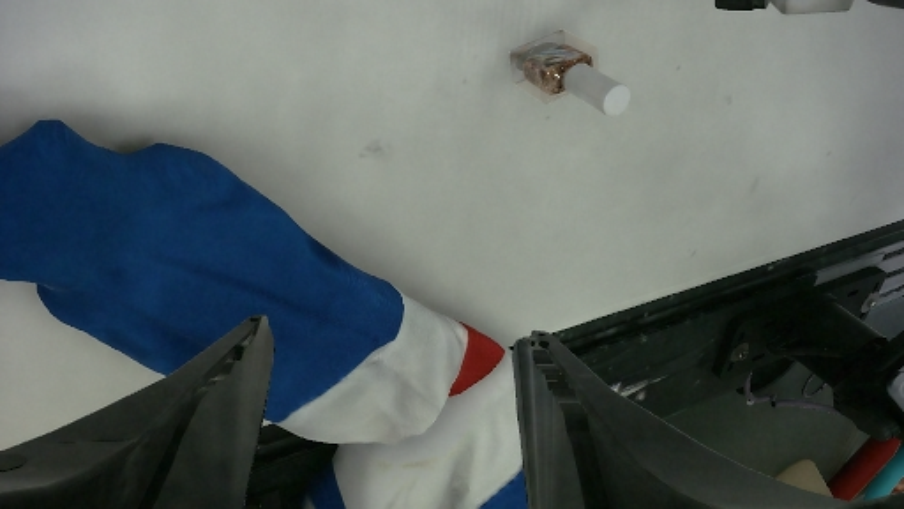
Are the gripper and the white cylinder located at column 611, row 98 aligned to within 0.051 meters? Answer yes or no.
no
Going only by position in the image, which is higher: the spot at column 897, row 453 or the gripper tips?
The gripper tips are higher in the image.
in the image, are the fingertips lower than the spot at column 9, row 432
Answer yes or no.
No.
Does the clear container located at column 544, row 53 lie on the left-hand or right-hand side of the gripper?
Hmm, right.
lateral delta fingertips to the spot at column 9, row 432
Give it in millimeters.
Probably 206 millimeters to the left.
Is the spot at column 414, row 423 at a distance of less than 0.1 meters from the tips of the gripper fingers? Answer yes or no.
no
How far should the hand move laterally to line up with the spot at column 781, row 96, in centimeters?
Roughly 24.0 centimeters to the right for the spot at column 781, row 96.
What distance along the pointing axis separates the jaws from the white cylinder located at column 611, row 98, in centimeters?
I'd say 16.6 centimeters.
